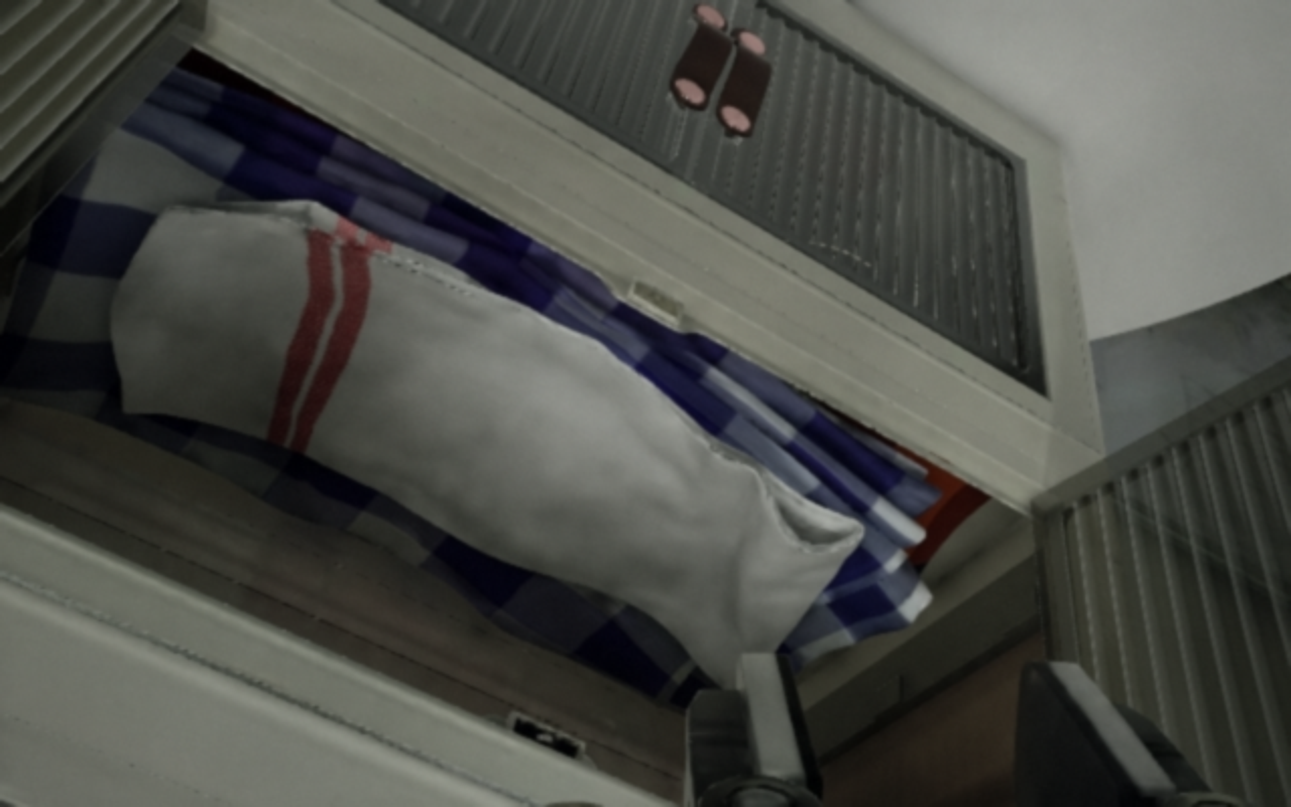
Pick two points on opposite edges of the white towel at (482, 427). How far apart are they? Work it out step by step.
Physical size ~ 30.7 cm
Endpoints: (129, 264), (825, 586)
Apparent size = sqrt((825 - 129)**2 + (586 - 264)**2) = 767 px
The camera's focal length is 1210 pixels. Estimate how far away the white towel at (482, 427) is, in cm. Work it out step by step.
Distance = focal length * physical size / apparent size = 1210 * 30.7 / 767 = 48.4 cm
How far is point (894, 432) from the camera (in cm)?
49.8
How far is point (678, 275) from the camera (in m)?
0.464
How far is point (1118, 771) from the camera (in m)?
0.129
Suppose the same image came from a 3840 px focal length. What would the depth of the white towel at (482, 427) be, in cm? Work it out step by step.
Distance = focal length * physical size / apparent size = 3840 * 30.7 / 767 = 153.7 cm
